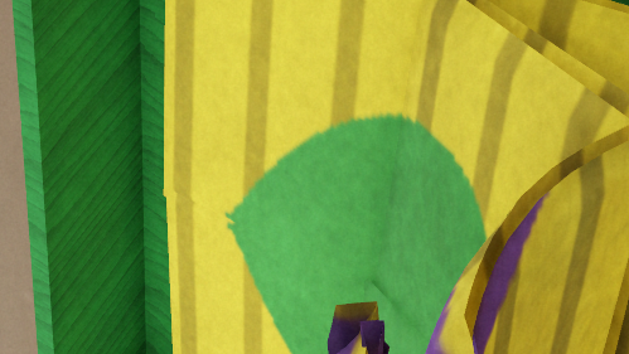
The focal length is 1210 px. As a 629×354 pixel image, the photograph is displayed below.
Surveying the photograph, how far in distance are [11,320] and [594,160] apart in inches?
12.51

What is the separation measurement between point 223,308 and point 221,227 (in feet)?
0.081

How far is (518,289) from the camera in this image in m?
0.165

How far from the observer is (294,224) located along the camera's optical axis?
300 mm

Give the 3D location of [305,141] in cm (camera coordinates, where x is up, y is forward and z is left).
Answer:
(0.8, 28.9, 0.2)

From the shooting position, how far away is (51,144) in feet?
1.096

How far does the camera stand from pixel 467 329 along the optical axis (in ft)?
0.482

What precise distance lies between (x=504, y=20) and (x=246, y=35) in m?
0.078

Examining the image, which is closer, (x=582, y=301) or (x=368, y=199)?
(x=582, y=301)

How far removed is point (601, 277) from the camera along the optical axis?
0.643 feet

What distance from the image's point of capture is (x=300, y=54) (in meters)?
0.281

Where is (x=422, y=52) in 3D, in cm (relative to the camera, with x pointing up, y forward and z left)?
(2.6, 25.4, -2.3)

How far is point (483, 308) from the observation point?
5.89 inches

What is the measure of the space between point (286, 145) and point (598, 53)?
8.6 cm

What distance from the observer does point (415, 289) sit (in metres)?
0.268

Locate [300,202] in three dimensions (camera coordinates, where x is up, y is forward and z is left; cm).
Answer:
(-0.6, 29.6, 0.3)

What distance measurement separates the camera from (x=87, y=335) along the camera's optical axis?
1.217 feet

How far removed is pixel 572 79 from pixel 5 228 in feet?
0.902

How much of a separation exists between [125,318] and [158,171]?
2.04 inches
